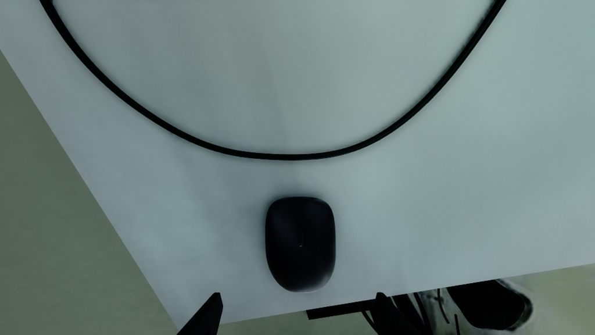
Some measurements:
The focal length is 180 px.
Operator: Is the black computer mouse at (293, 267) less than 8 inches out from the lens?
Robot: Yes.
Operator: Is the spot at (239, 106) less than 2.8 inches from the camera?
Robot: No.
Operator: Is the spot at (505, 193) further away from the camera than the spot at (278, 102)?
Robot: Yes.
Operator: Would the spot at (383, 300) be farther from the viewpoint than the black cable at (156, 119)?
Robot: No.
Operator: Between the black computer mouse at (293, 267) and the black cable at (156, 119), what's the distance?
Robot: 6.8 inches.
